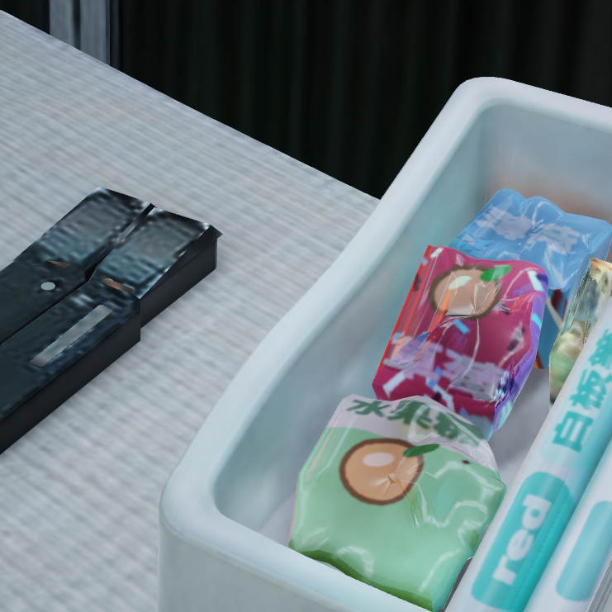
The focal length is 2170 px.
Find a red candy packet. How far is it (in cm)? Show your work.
Location: (452, 318)
Edge pixels: (401, 309), (534, 362)
Apparent size = √((534 − 401)² + (362 − 309)²) = 143 px
Actual size ≈ 3.4 cm
Distance from the camera = focal length × actual size ÷ apparent size = 2170 × 3.4 ÷ 143 = 51.6 cm
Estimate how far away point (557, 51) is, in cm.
136.7
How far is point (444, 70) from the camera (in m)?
1.411
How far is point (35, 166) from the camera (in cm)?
94.3
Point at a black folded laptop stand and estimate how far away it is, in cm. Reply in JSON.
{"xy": [66, 293], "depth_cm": 84.1}
